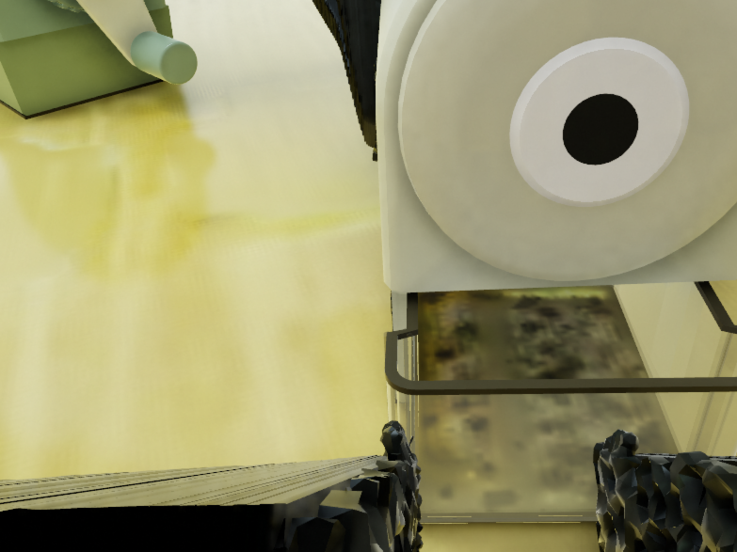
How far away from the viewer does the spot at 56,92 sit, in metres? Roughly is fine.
0.24 metres
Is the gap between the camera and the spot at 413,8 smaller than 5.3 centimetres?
no
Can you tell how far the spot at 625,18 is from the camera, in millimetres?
70 millimetres
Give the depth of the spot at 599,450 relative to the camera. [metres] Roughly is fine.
0.08 metres
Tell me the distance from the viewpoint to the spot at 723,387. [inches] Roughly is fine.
3 inches
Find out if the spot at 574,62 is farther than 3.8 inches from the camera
no
